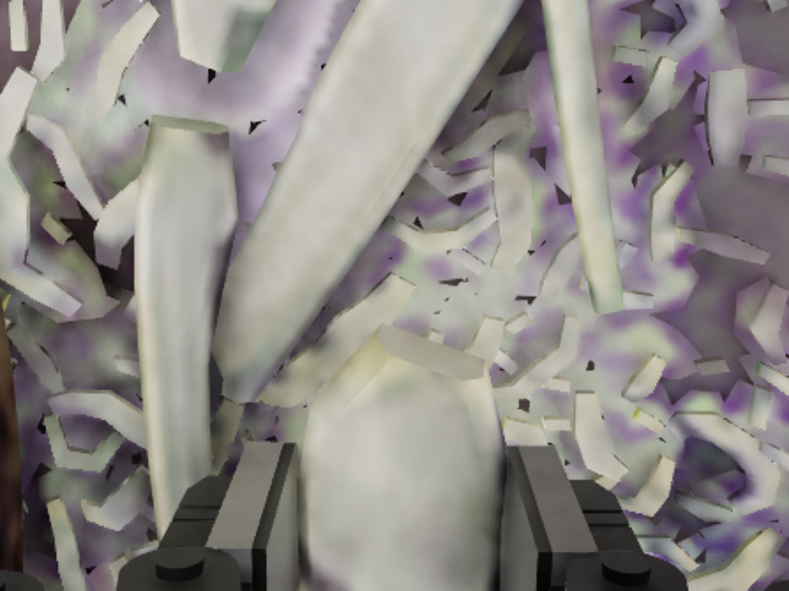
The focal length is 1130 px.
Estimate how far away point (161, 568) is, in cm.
11.1
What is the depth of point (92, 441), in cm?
19.4
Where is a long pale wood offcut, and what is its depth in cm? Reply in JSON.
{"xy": [304, 219], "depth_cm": 16.0}
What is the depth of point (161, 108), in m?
0.159
